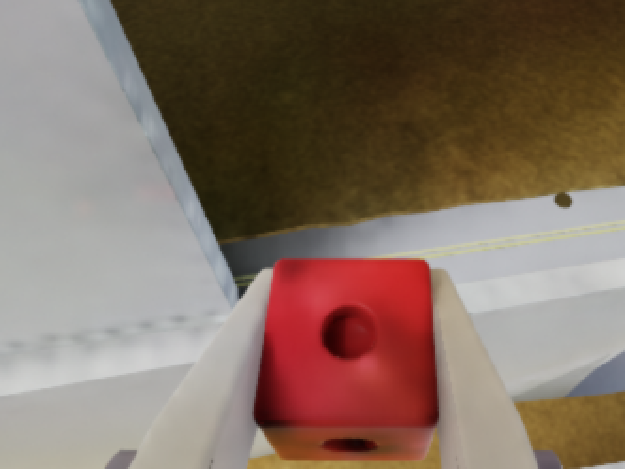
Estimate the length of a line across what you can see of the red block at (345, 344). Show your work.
Real span ≈ 4.4 cm
Edges: (345, 258), (345, 460)
Span in the image = 460 - 258 = 202 px
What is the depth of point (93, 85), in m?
0.128
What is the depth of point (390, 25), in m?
0.364
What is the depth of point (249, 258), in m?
0.260
